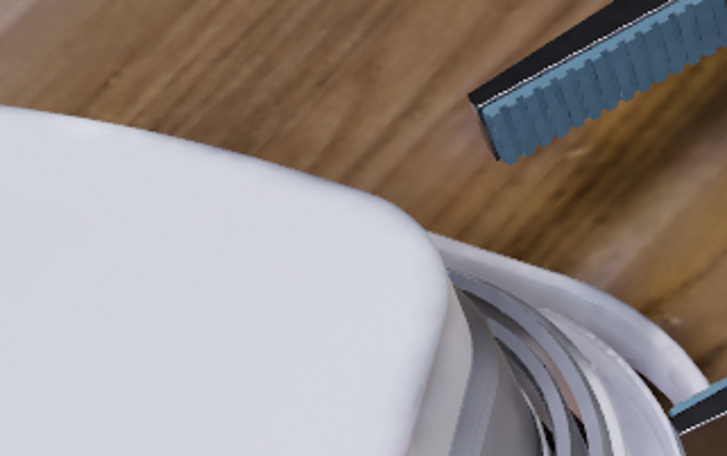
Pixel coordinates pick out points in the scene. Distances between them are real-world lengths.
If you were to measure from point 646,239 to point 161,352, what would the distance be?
0.620 feet

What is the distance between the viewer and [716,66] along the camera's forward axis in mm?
885

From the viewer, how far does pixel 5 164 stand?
0.737 meters

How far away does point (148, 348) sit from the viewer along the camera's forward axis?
709mm

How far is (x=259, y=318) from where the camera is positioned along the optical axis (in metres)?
0.710

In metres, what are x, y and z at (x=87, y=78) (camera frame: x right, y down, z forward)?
(-0.072, -0.039, 0.902)

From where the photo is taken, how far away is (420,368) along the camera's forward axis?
700 mm

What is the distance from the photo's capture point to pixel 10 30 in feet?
2.994

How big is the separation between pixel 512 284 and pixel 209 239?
0.428ft

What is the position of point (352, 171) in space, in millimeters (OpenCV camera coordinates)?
(-3, -14, 878)

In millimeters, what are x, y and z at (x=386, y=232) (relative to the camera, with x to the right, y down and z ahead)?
(5, 1, 718)

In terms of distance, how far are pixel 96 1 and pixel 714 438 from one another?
0.267 metres

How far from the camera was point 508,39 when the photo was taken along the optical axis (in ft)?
2.938

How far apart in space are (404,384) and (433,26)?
0.719ft

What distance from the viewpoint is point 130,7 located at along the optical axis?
35.94 inches

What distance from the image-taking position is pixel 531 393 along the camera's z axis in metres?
0.804
